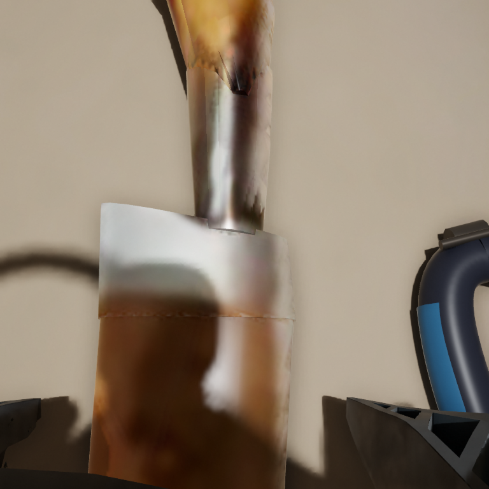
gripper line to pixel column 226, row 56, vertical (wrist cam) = 0.081 metres up
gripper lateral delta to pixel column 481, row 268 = 0.073 metres to the right
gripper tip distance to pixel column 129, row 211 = 0.049 metres
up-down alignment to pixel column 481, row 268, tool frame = 0.028 metres up
